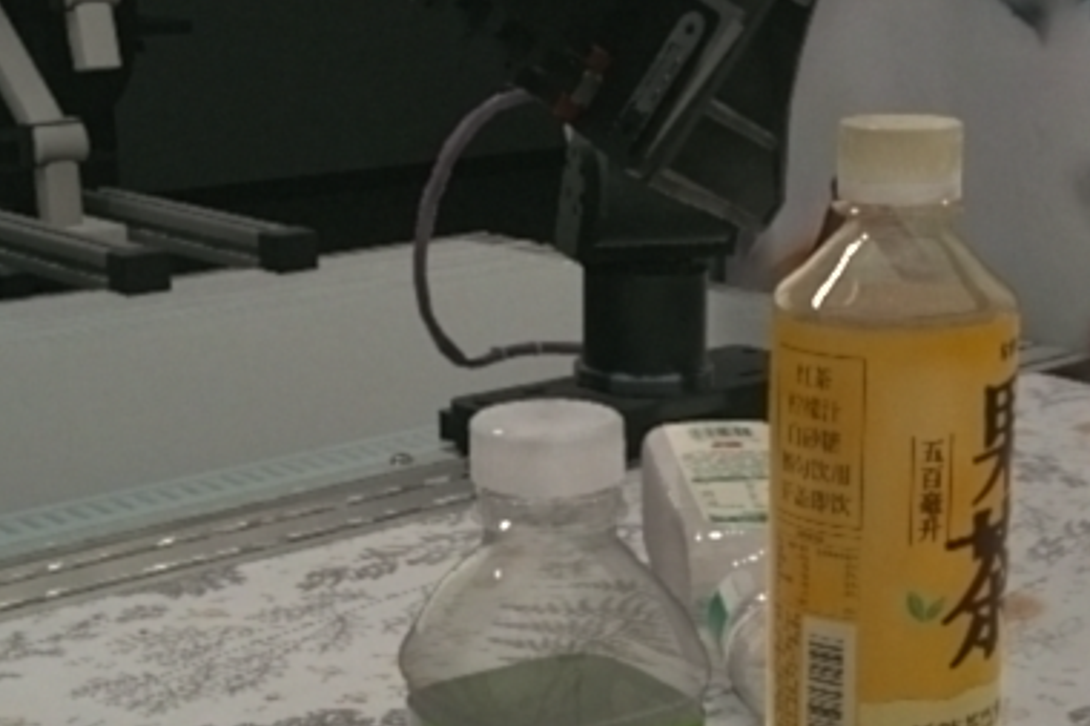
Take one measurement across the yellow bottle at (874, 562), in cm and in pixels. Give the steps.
Real size ~ 6.2 cm
Opposite edges: (769, 559), (1009, 566)
Apparent size = sqrt((1009 - 769)**2 + (566 - 559)**2) = 240 px
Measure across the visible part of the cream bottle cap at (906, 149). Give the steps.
Real size ~ 3.0 cm
Opposite edges: (837, 149), (960, 149)
Apparent size = 960 - 837 = 123 px
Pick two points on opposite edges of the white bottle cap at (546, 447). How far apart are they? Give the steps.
Real size ~ 3.2 cm
Opposite edges: (470, 447), (622, 447)
Apparent size = 622 - 470 = 152 px
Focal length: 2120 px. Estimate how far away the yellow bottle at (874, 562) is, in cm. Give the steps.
Distance from the camera = focal length * real size / apparent size = 2120 * 6.2 / 240 = 54.8 cm
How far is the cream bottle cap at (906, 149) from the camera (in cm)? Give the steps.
Distance from the camera = focal length * real size / apparent size = 2120 * 3.0 / 123 = 51.7 cm
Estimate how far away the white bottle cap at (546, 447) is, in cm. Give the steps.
Distance from the camera = focal length * real size / apparent size = 2120 * 3.2 / 152 = 44.6 cm
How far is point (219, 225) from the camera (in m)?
1.517
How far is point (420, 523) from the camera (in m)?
0.929
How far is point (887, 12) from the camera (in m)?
1.314
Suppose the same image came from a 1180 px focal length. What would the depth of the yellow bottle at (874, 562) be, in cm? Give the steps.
Distance from the camera = focal length * real size / apparent size = 1180 * 6.2 / 240 = 30.5 cm
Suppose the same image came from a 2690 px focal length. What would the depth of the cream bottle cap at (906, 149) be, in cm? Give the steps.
Distance from the camera = focal length * real size / apparent size = 2690 * 3.0 / 123 = 65.6 cm
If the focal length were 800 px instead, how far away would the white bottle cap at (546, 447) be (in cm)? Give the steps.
Distance from the camera = focal length * real size / apparent size = 800 * 3.2 / 152 = 16.8 cm
